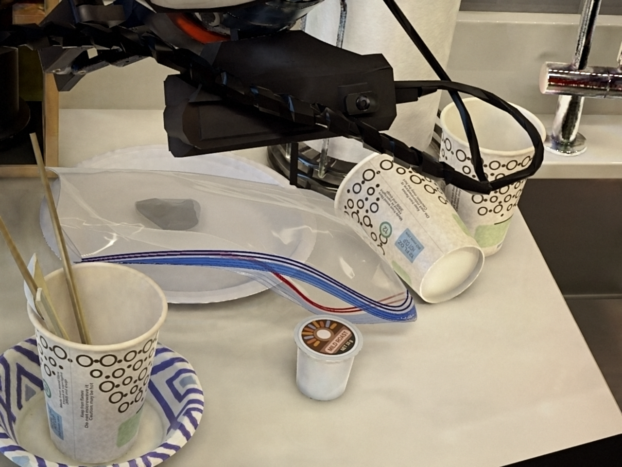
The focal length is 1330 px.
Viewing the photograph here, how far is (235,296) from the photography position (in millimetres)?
1035

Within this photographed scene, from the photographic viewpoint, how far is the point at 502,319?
1.083 meters

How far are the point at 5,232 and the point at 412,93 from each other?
251 mm

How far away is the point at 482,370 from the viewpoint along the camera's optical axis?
1029mm

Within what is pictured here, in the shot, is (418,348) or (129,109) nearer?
(418,348)

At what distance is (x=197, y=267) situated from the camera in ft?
3.576

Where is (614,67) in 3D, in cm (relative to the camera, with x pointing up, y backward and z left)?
(15.9, -128.0, -29.2)

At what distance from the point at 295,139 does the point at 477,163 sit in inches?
4.32

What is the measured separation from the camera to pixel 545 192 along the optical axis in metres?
1.315

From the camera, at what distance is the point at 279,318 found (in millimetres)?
1052

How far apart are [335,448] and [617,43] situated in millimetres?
594

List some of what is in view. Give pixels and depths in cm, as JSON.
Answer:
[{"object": "wooden chopstick", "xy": [50, 200], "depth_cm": 86.8}, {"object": "white coffee pod", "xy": [320, 340], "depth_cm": 96.3}, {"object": "pale utensil", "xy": [43, 302], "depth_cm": 81.5}, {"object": "clear zip plastic bag", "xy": [260, 234], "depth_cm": 99.2}]

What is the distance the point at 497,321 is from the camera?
108.0 centimetres

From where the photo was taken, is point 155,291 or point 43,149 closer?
point 155,291

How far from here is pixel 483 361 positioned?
103.8 cm

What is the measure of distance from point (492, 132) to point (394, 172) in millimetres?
112

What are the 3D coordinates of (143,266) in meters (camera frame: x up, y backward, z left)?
(-0.027, -1.083, 0.136)
